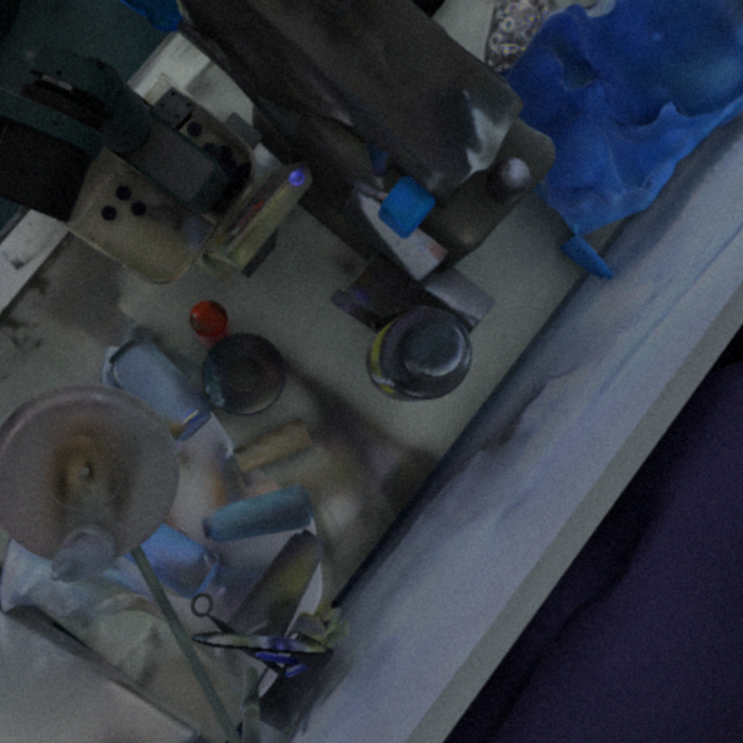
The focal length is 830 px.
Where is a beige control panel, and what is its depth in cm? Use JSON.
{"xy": [252, 249], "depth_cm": 71.6}
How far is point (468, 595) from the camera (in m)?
0.658
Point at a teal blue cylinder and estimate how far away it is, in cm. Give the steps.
Position in the image: (239, 514)
Endpoints: (203, 527), (311, 503)
Size in pixels = √((311 - 203)² + (527 - 503)²) = 111 px
Real size ≈ 11.7 cm
Distance from the camera = focal length × real size / size in pixels = 830 × 11.7 / 111 = 87.5 cm
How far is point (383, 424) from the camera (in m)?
0.952
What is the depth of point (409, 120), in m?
0.653
